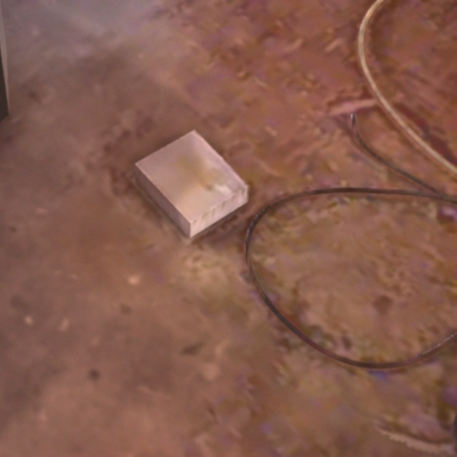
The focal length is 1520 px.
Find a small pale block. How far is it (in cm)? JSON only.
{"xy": [192, 182], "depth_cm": 151.8}
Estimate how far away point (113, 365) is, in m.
1.448
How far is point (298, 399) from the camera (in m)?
1.430
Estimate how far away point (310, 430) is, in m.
1.414
